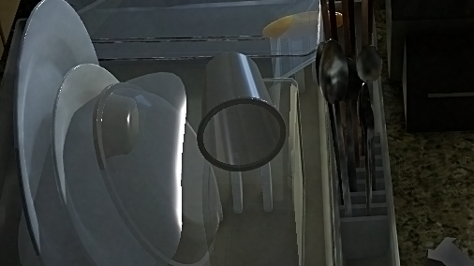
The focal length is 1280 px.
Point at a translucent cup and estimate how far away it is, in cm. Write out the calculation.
Pixel: (244, 108)
Opposite edges: (196, 133), (269, 96)
Apparent span = √((269 - 196)² + (133 - 96)²) = 82 px
Physical span ≈ 7.1 cm
Distance = focal length × physical span / apparent span = 1280 × 7.1 / 82 = 110.8 cm
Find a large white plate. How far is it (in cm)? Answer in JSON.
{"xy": [40, 67], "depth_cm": 111.9}
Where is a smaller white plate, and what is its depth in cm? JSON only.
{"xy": [89, 75], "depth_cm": 116.6}
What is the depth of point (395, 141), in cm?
137.8
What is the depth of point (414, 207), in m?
1.30
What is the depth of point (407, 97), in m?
1.35
